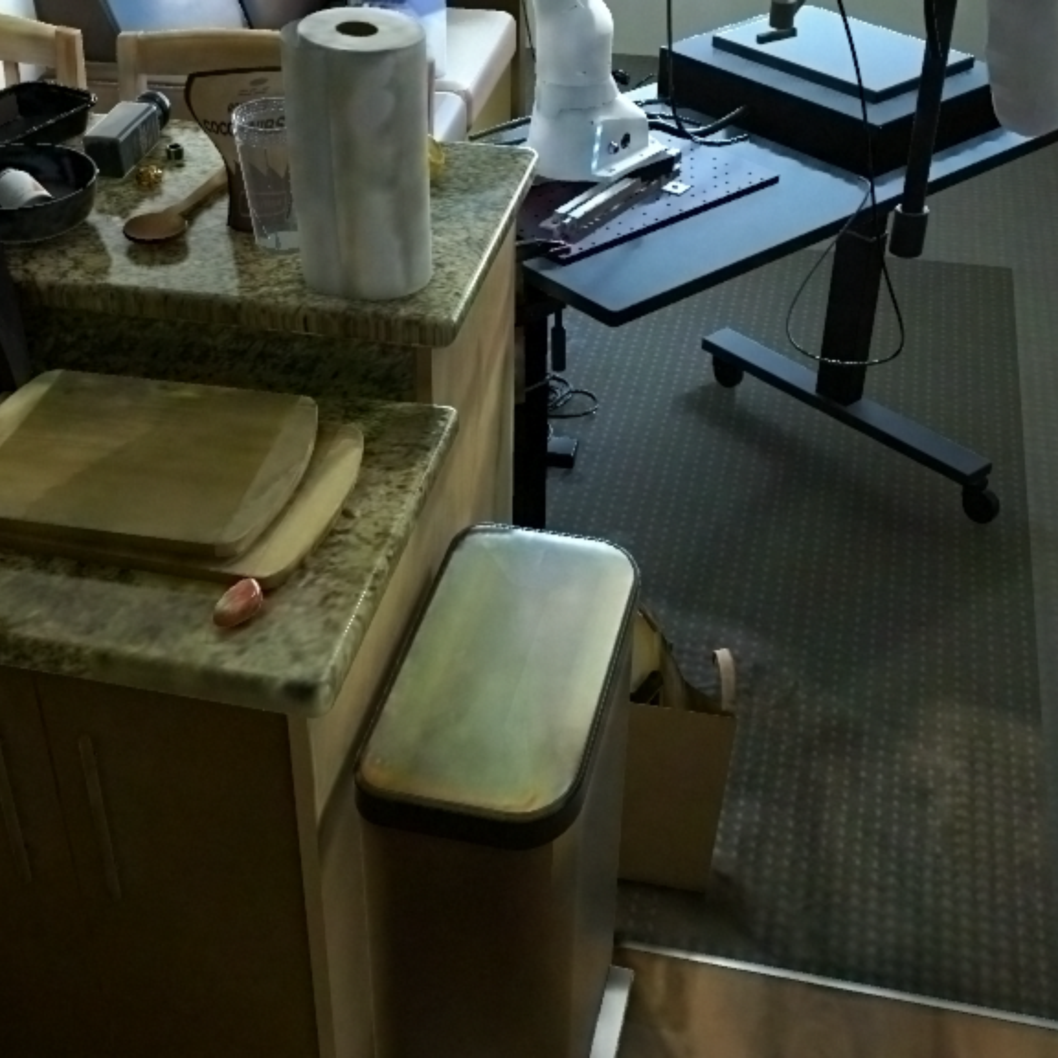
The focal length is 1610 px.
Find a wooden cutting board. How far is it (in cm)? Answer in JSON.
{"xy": [147, 469], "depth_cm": 166.6}
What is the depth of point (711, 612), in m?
2.860
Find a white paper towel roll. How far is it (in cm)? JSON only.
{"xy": [384, 232], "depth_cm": 172.4}
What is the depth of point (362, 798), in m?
1.588
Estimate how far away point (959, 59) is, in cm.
265.8
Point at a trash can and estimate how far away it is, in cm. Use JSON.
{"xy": [483, 711], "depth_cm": 166.2}
